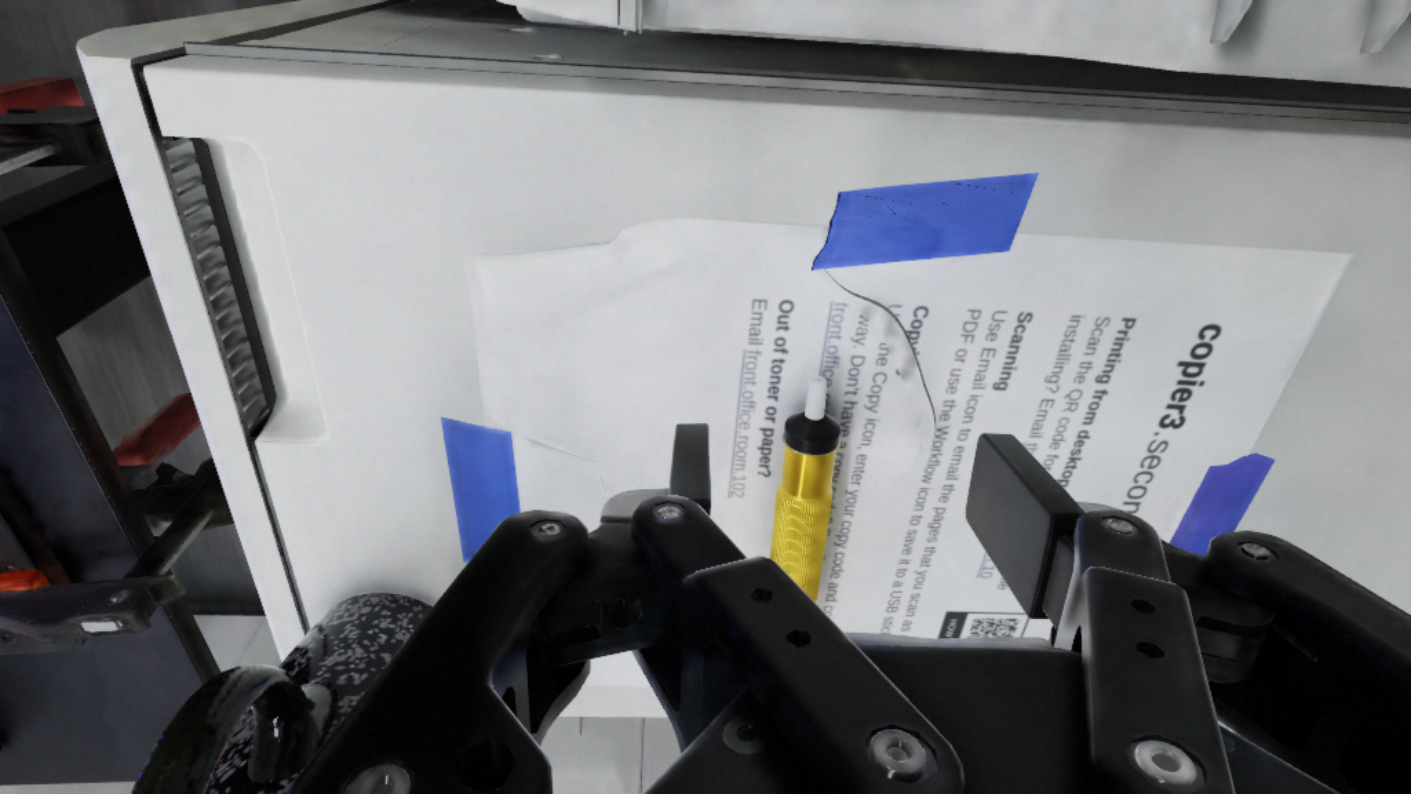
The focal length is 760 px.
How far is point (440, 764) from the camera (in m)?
0.074
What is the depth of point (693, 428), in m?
0.160
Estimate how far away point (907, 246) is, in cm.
23.6
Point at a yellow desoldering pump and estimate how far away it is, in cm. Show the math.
Location: (810, 429)
Edge pixels: (778, 483), (832, 491)
Size in the image = √((832 - 778)² + (491 - 483)²) = 55 px
Physical size ≈ 1.9 cm
Depth = focal length · physical size / size in the image = 760 · 1.9 / 55 = 26.3 cm
